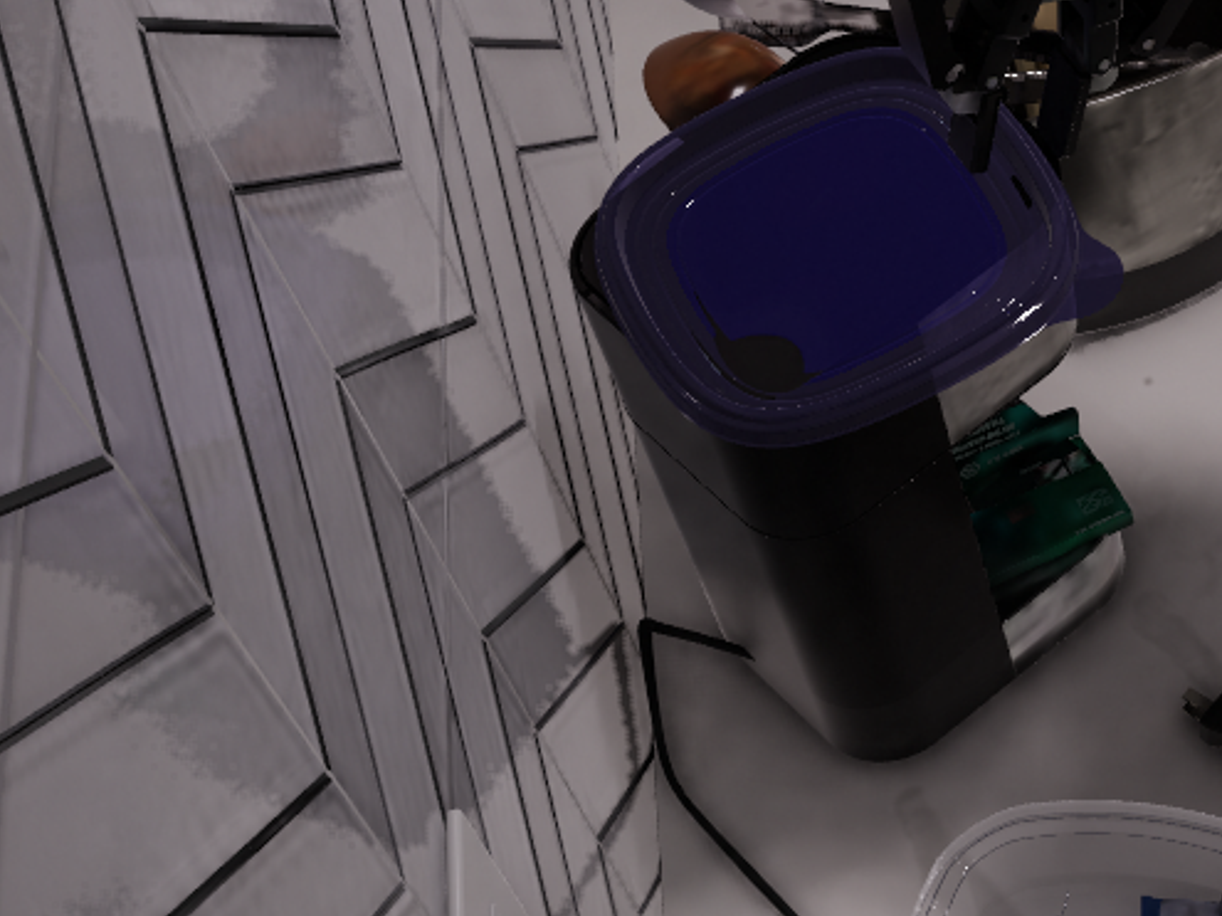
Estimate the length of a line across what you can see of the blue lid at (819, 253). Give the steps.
Physical size ≈ 17.2 cm
Opposite edges: (632, 350), (1034, 143)
Size in the image = sqrt((1034 - 632)^2 + (350 - 143)^2) = 452 px
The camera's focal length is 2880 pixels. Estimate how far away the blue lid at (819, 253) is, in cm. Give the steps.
Depth = focal length * physical size / size in the image = 2880 * 17.2 / 452 = 109.6 cm
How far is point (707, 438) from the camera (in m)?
1.099
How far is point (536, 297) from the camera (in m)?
1.223
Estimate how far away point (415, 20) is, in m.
1.092
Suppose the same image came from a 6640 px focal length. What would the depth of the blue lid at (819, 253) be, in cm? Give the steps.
Depth = focal length * physical size / size in the image = 6640 * 17.2 / 452 = 252.7 cm
